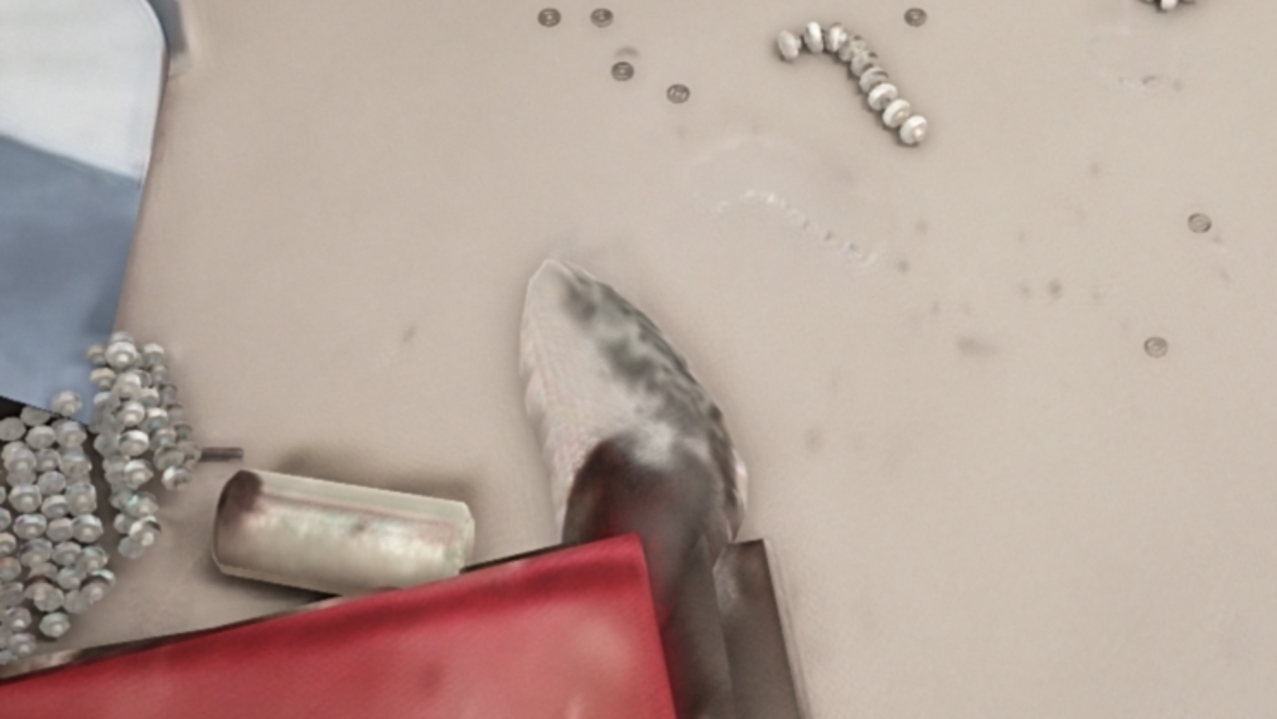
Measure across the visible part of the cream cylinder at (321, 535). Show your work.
Physical size ≈ 12.6 cm
Endpoints: (213, 519), (470, 559)
Apparent size = √((470 − 213)² + (559 − 519)²) = 260 px
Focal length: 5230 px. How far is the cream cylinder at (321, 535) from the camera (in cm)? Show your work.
Distance from the camera = focal length × physical size / apparent size = 5230 × 12.6 / 260 = 253.5 cm
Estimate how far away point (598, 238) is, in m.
2.693
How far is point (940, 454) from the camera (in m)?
2.612
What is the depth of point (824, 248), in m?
2.692
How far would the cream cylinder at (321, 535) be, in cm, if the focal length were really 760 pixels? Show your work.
Distance from the camera = focal length × physical size / apparent size = 760 × 12.6 / 260 = 36.8 cm
